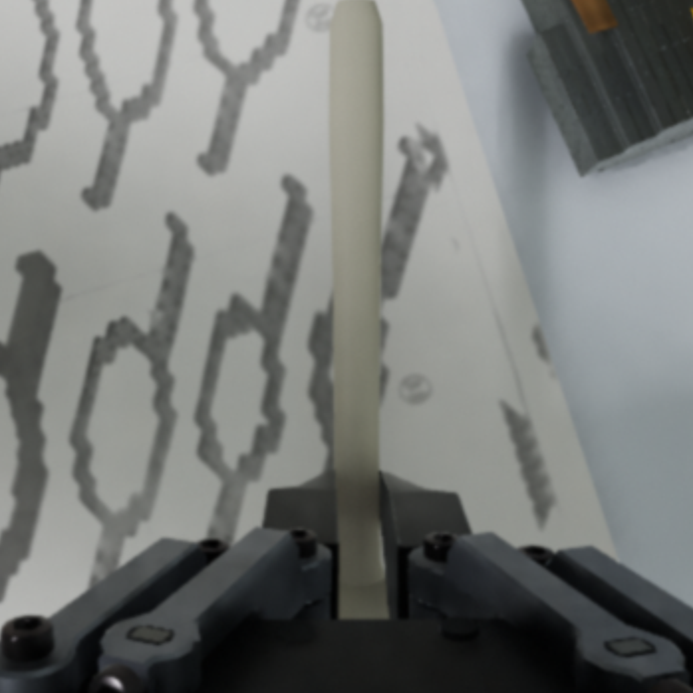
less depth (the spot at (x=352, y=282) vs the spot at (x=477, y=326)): The spot at (x=352, y=282)
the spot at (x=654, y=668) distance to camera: 4.7 inches
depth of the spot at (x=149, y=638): 4.8 inches
